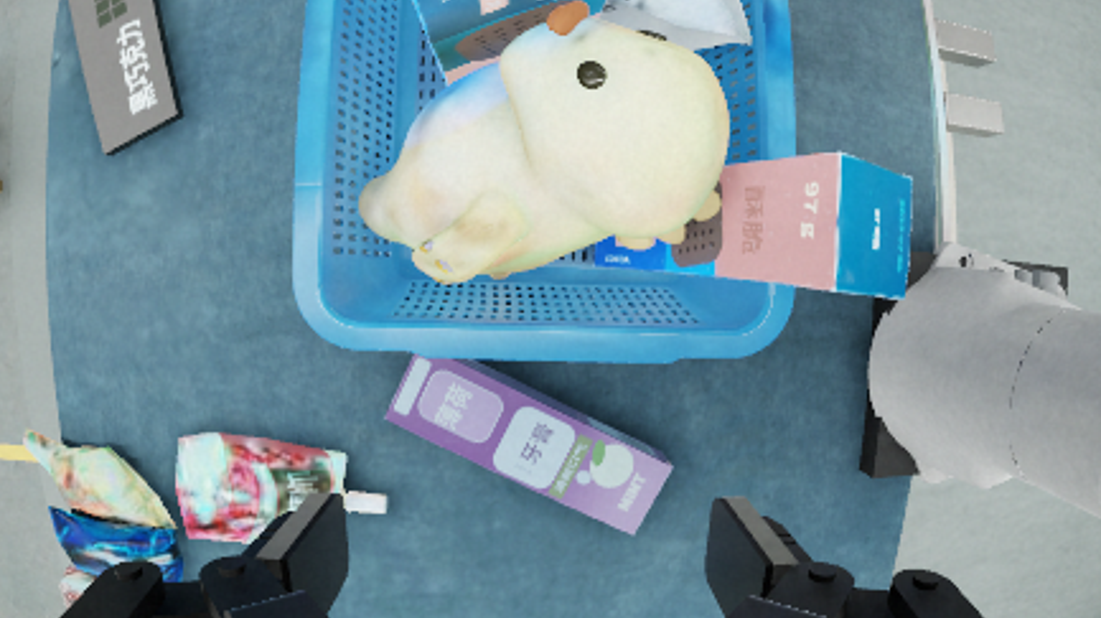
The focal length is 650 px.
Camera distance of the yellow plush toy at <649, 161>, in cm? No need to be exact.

24

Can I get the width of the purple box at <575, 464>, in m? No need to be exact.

0.06

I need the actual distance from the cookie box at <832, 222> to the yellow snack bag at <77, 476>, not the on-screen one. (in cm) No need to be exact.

52

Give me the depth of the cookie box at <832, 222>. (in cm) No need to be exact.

22

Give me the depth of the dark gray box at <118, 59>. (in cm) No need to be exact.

38

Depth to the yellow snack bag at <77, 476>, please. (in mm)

413

